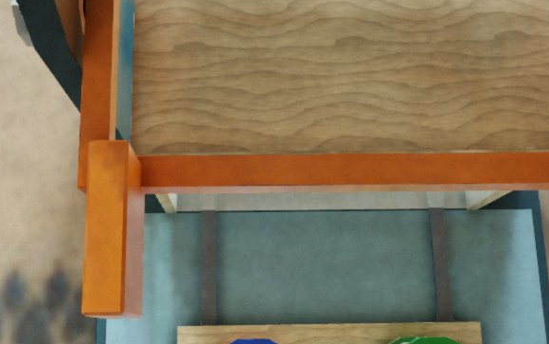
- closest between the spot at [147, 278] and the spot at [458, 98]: spot at [458, 98]
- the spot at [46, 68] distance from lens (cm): 34.6
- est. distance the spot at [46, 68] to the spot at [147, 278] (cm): 14.3
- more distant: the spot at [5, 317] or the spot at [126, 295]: spot at [5, 317]
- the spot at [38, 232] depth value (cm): 31.8
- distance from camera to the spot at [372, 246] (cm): 31.9
